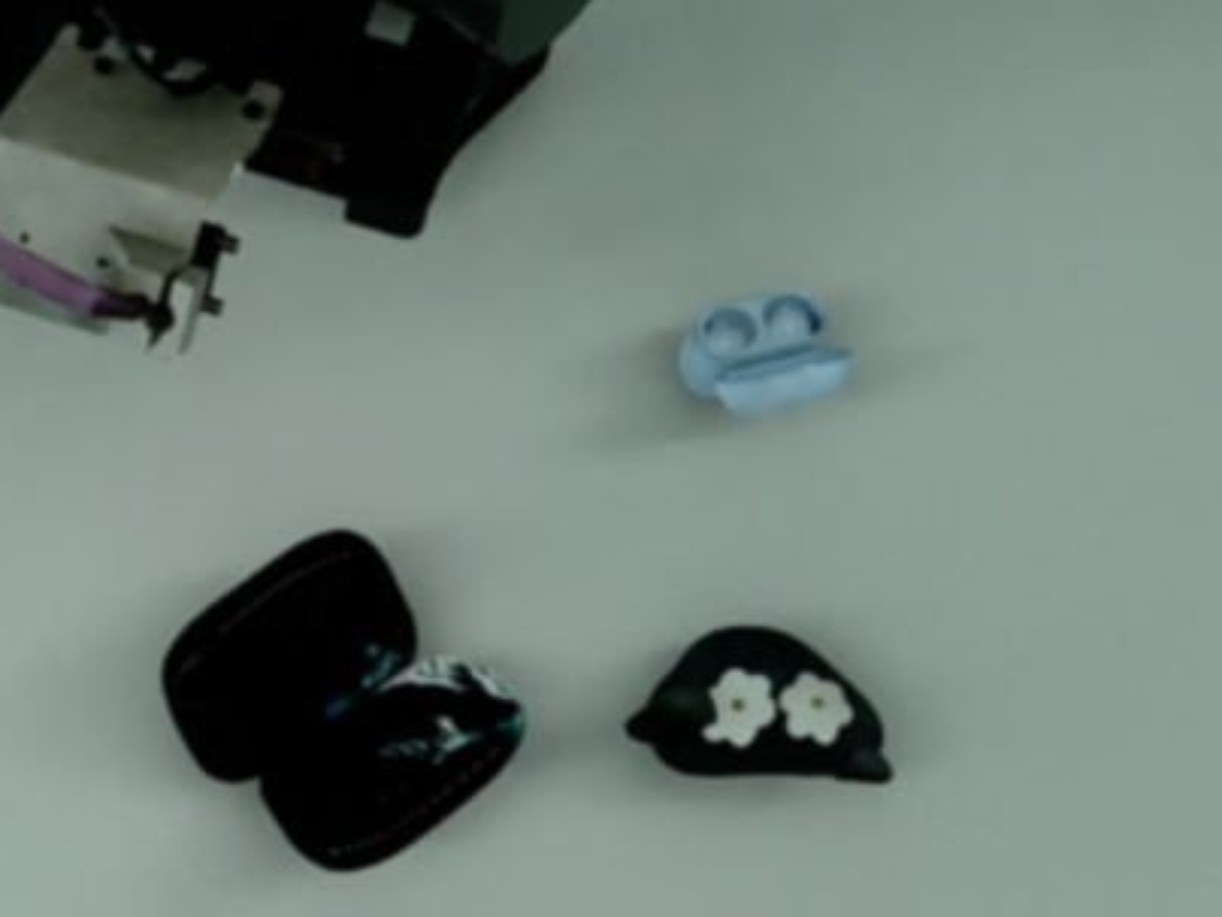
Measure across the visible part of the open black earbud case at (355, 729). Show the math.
True size ≈ 9.2 cm
Opposite edges: (225, 593), (444, 822)
Size in the image = √((444 − 225)² + (822 − 593)²) = 317 px
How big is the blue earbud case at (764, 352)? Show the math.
True size ≈ 4.7 cm
Opposite edges: (681, 372), (822, 340)
Size in the image = √((822 − 681)² + (372 − 340)²) = 145 px
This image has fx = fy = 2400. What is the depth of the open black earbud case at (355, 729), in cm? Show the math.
Depth = focal length × true size ÷ size in the image = 2400 × 9.2 ÷ 317 = 69.7 cm
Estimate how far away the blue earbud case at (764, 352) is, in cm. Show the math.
Depth = focal length × true size ÷ size in the image = 2400 × 4.7 ÷ 145 = 77.8 cm
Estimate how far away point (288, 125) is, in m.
0.61
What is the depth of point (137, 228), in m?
0.58
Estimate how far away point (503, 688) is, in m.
0.72
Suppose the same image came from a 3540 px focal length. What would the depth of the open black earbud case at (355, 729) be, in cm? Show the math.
Depth = focal length × true size ÷ size in the image = 3540 × 9.2 ÷ 317 = 102.7 cm
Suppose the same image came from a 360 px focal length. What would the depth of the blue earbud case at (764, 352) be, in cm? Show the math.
Depth = focal length × true size ÷ size in the image = 360 × 4.7 ÷ 145 = 11.7 cm
